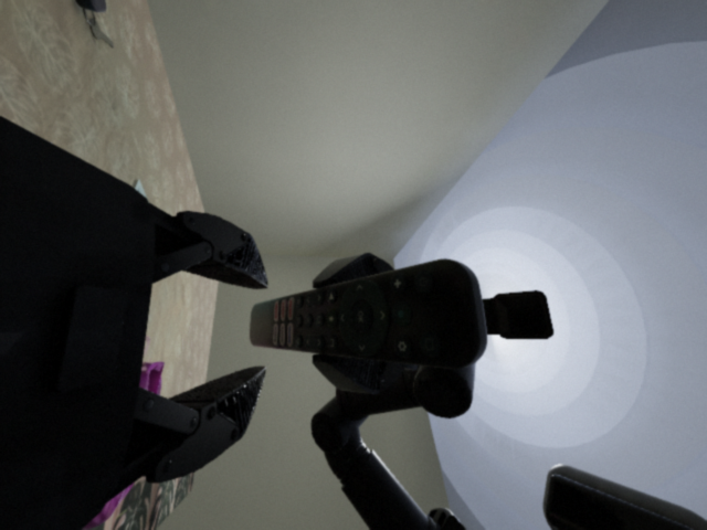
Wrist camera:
pointing at point <349, 470>: required horizontal and vertical move
Measure in cm. Answer: Right: 2.7 cm, then down: 26.8 cm
How far would the fingers have to move in a straight line to touch point <599, 507>? Measure in cm. Answer: 45.0 cm
lateral/vertical alignment correction for point <471, 392>
Measure in cm. Answer: Right: 20.5 cm, then down: 8.7 cm
Tell me how much farther the gripper must advance to line up with point <471, 392>. Measure in cm. Answer: 17.2 cm
What's the remaining forward stroke to point <349, 470>? Measure in cm. Answer: 33.5 cm
